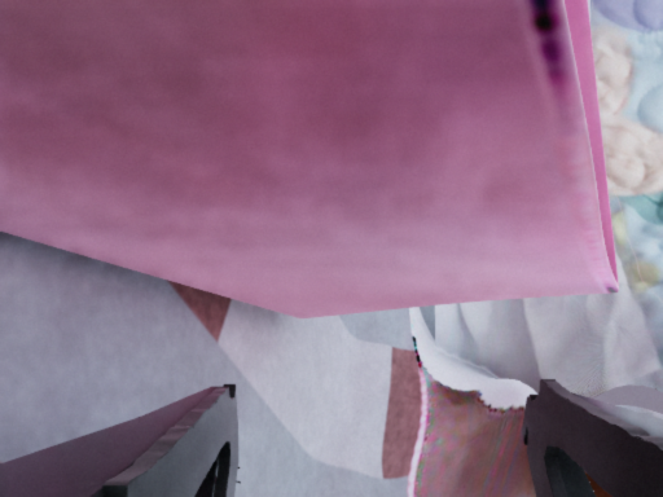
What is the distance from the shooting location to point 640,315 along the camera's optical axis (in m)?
0.316

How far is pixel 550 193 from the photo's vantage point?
0.118 m

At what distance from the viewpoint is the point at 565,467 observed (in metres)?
0.125

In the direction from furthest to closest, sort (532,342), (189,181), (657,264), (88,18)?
(532,342) > (657,264) > (189,181) > (88,18)

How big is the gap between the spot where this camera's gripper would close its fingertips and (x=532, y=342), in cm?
24.4

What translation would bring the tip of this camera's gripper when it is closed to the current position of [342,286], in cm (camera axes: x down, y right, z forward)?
(-2.0, -0.7, 7.3)

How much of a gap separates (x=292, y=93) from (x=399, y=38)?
1.7 centimetres

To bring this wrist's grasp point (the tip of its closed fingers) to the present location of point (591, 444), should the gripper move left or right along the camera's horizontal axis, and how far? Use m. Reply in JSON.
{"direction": "right", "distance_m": 0.028}

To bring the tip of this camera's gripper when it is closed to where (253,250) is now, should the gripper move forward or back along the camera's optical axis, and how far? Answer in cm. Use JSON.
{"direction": "forward", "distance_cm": 2.5}

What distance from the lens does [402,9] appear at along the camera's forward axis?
0.067 m

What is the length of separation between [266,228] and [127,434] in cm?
5.9

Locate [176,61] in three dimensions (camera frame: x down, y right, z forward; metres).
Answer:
(-0.020, -0.017, 0.076)

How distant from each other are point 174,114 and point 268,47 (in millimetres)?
21

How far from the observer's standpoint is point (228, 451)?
0.406 ft

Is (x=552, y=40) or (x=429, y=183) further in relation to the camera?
(x=429, y=183)

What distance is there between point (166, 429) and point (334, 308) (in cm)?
15.1

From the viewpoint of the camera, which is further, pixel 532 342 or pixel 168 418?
pixel 532 342

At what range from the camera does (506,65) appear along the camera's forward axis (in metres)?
0.077

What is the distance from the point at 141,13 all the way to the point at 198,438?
56 millimetres

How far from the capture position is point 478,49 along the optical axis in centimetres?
7.4

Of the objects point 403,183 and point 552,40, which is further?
point 403,183

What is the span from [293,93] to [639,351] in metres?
0.269

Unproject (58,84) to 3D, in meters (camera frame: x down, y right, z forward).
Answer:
(-0.019, -0.031, 0.082)

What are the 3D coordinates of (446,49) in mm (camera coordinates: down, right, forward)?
(-21, 12, 74)

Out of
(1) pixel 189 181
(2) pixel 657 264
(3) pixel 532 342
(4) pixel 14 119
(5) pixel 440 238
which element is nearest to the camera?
(4) pixel 14 119

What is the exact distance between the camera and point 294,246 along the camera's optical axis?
15.7 centimetres

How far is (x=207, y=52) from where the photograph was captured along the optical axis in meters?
0.075
